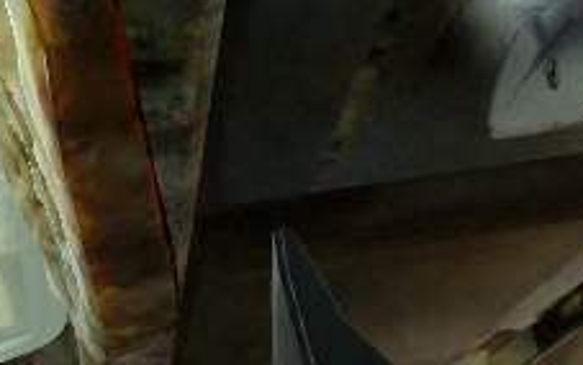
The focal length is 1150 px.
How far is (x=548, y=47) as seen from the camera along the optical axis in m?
0.232

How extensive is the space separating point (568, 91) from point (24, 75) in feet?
0.441

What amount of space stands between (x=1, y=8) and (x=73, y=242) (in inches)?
1.10

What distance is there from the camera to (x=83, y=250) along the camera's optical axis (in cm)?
12.8

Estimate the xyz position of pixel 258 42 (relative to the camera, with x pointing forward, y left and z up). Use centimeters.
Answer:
(22.7, 0.7, 2.8)

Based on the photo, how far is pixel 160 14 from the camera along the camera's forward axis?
6.26 inches

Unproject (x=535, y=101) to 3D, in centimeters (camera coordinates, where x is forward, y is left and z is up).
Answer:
(24.2, -5.0, 1.7)

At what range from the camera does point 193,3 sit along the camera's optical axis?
0.160m

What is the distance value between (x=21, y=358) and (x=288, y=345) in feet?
2.332

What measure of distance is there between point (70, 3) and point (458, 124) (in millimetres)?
191

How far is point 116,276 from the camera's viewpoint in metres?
0.132

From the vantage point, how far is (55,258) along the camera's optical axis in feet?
0.567

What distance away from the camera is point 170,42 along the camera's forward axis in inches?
6.58

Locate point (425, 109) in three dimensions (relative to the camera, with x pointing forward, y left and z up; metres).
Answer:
(0.274, -0.031, 0.017)

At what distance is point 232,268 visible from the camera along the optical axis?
0.367 m

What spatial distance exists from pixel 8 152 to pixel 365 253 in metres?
0.217

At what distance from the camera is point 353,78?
25.1cm
